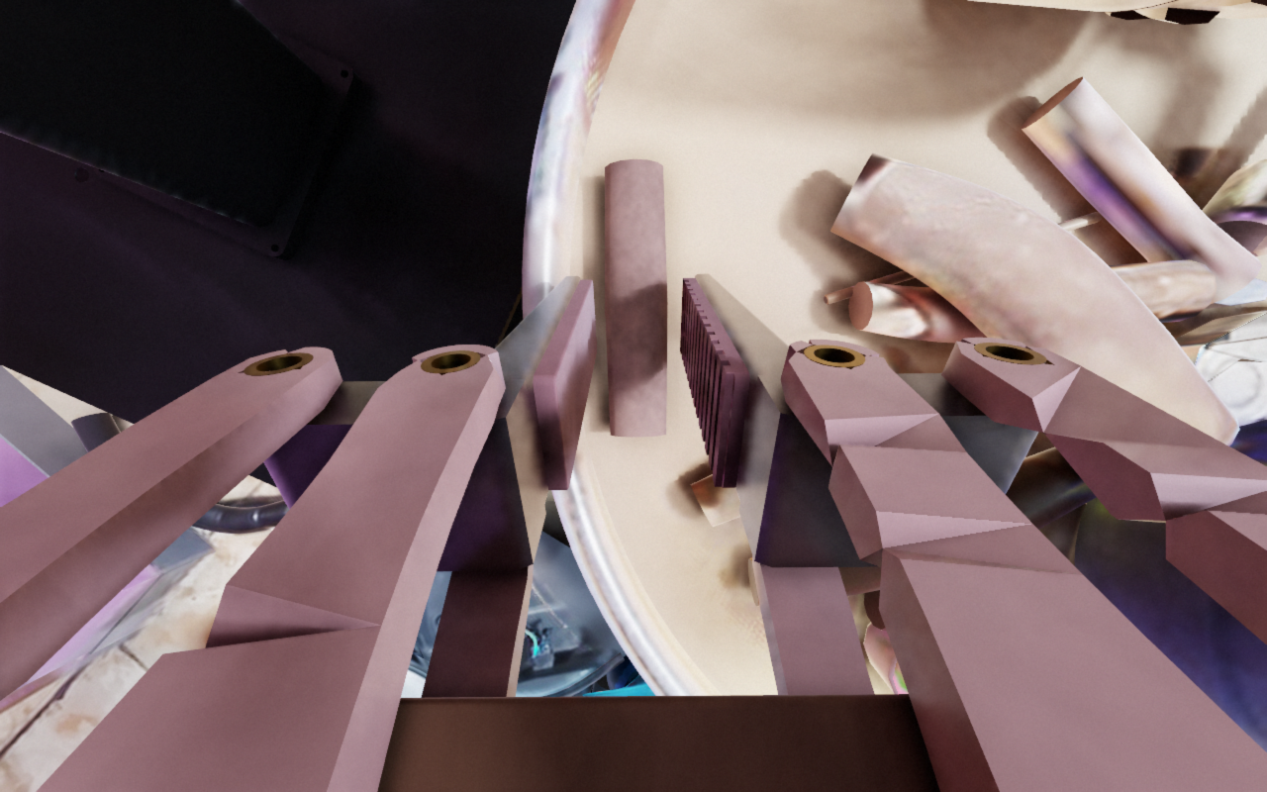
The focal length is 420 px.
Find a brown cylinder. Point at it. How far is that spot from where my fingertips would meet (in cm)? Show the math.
Where the fingertips would meet: at (638, 316), depth: about 10.7 cm
Brown cylinder: at (624, 257), depth: about 11.2 cm
Forward = object depth - fingertip depth = 11.2 - 10.7 = 0.5 cm
Right of the fingertips: about -0.4 cm
Down from the fingertips: about -1.7 cm
Total distance = sqrt(forward^2 + right^2 + down^2) = sqrt(0.5^2 + (-0.4)^2 + (-1.7)^2) = 1.8 cm
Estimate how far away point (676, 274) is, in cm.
12.4
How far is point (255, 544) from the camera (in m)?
0.725
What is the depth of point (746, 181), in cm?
12.2
